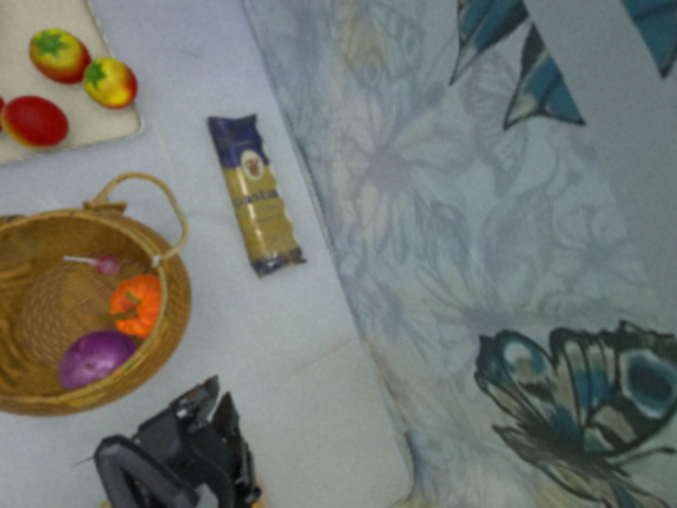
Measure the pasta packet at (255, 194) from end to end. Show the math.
Real span ≈ 28.1 cm
Edge pixels: (229, 118), (282, 270)
Apparent span = √((282 − 229)² + (270 − 118)²) = 161 px
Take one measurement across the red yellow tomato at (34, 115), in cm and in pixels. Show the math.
Real span ≈ 6.7 cm
Edge pixels: (34, 95), (34, 148)
Apparent span = 148 − 95 = 53 px
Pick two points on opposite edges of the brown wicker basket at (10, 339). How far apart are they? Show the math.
Real span ≈ 22.0 cm
Edge pixels: (19, 214), (86, 411)
Apparent span = √((86 − 19)² + (411 − 214)²) = 208 px
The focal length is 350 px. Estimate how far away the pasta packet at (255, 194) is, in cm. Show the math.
Distance from the camera = focal length × real span ÷ apparent span = 350 × 28.1 ÷ 161 = 61.1 cm
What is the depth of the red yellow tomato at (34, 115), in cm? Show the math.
Distance from the camera = focal length × real span ÷ apparent span = 350 × 6.7 ÷ 53 = 44.2 cm
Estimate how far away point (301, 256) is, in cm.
60.4
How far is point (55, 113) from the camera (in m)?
0.47
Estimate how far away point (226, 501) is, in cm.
18.9
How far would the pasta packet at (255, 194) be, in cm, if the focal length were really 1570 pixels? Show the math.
Distance from the camera = focal length × real span ÷ apparent span = 1570 × 28.1 ÷ 161 = 274.0 cm
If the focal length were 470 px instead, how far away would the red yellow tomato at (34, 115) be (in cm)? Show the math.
Distance from the camera = focal length × real span ÷ apparent span = 470 × 6.7 ÷ 53 = 59.4 cm
